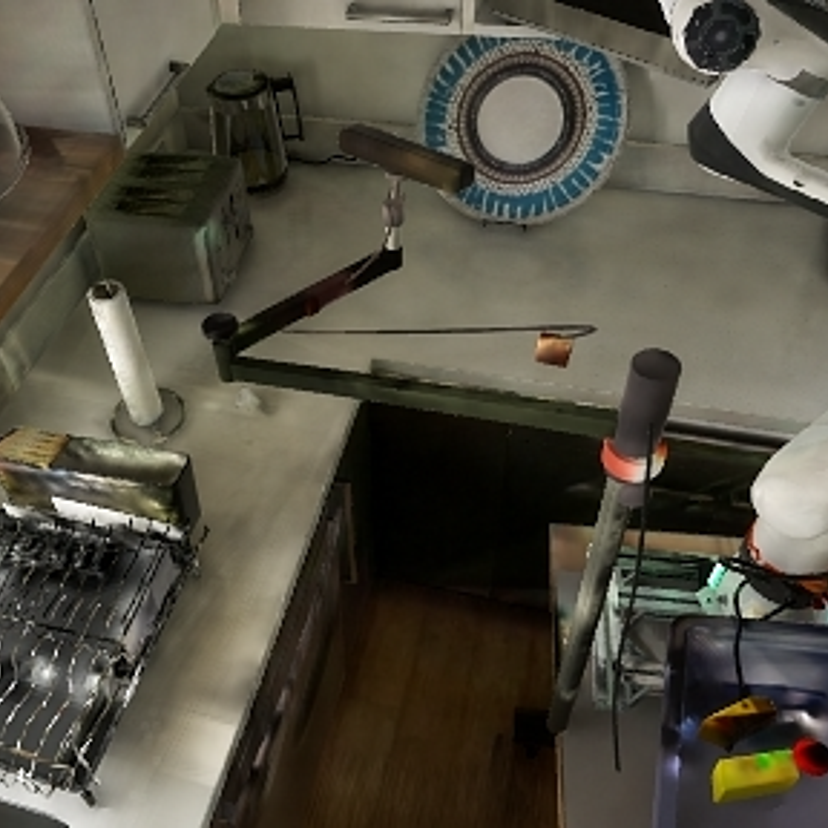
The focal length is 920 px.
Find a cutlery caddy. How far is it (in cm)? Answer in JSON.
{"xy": [127, 487], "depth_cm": 134.7}
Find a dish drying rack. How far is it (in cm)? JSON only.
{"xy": [12, 697], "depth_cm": 126.0}
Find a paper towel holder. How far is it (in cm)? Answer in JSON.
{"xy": [125, 334], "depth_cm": 150.0}
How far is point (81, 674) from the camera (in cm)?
127.3
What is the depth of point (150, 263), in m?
1.82
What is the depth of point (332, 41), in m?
2.00
